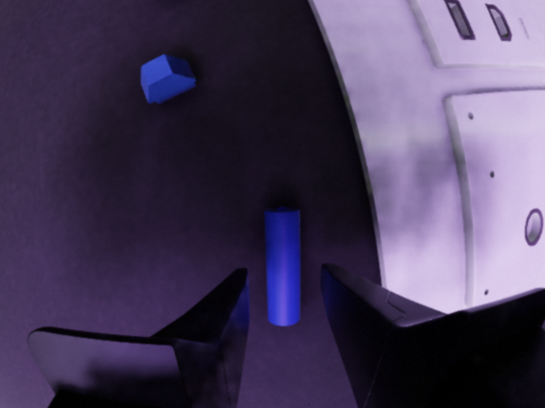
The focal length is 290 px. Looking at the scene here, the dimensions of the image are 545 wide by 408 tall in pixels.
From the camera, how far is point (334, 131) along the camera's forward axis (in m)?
0.122

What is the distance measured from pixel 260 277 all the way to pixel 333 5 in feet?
0.428

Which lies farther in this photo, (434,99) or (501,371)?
(434,99)

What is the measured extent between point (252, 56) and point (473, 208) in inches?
4.85

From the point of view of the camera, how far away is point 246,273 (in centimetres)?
9.8

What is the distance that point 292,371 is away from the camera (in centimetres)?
13.3

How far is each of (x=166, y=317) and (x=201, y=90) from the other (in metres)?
0.108

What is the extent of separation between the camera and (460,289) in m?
0.129

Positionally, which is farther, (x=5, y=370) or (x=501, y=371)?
(x=5, y=370)

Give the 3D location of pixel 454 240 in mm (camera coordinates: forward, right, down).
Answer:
(125, 92, 17)

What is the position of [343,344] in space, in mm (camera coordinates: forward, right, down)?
(82, 23, 44)

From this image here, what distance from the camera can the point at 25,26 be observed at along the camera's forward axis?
0.103 m

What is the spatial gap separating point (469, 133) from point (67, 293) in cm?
21.8

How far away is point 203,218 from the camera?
12.2 cm

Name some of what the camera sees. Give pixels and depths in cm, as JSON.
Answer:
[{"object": "thin blue rod", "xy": [277, 253], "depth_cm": 11.2}, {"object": "small blue block", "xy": [165, 82], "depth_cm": 9.4}]

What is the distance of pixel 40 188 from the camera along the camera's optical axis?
115 millimetres

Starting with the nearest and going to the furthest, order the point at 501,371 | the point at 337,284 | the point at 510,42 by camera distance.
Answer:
the point at 501,371 → the point at 337,284 → the point at 510,42

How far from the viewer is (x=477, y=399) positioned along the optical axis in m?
0.031
